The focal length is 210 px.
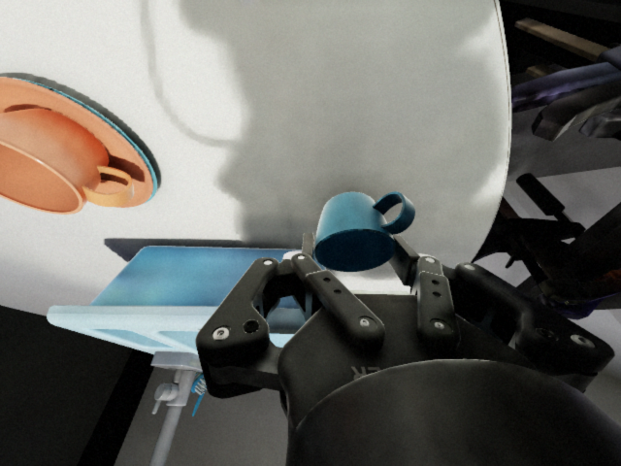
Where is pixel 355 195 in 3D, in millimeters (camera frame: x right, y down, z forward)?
(33, -28, 156)

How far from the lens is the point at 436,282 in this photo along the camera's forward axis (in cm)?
9.6

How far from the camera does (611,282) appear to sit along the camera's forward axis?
26.4 centimetres

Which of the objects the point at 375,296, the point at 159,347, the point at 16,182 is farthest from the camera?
the point at 159,347

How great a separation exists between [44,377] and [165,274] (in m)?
1.074

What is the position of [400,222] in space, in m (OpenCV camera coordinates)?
(0.055, -0.006, 0.130)

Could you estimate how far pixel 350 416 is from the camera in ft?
0.124

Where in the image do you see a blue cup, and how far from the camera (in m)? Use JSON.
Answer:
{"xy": [339, 247], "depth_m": 0.186}

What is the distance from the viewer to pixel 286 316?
17.6 cm

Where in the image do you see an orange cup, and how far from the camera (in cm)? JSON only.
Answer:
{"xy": [46, 147], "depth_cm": 11.6}

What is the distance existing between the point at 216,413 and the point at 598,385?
1438 millimetres

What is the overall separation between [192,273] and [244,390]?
0.174m

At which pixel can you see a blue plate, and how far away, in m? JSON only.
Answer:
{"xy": [152, 174], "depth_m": 0.164}

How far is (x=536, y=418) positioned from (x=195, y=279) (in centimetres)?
23.8

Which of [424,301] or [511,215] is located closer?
[424,301]

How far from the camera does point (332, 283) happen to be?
0.302 ft

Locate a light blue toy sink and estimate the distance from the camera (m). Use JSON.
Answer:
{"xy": [154, 338], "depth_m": 0.217}

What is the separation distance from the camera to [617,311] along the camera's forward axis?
91.5cm

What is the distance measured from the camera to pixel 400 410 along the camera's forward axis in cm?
3.5

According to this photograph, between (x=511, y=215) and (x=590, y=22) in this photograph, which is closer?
(x=511, y=215)

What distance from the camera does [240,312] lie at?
0.081 meters
